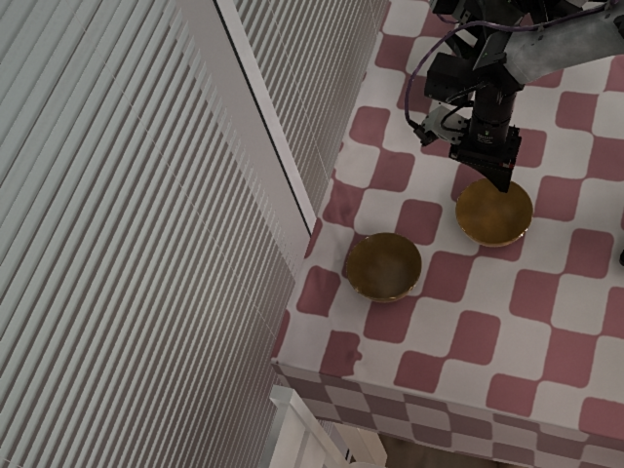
1. Please tell me the depth of the spot at (456, 6) as seen from the camera. Roughly is fine.
Approximately 1.4 meters.
2. How far does the brown bowl at pixel (482, 212) lie from the point of view of this shot? Roughly is fine.
1.3 meters.
3. How much farther away does the spot at (544, 17) sit than the spot at (552, 59)? Roughly is fine.
The spot at (544, 17) is 0.4 meters farther back.
4. Is the camera closer to the spot at (517, 227) than to the spot at (594, 15)?
No.
5. Can you tell if the spot at (512, 1) is more than 0.7 meters away from the camera?
Yes.
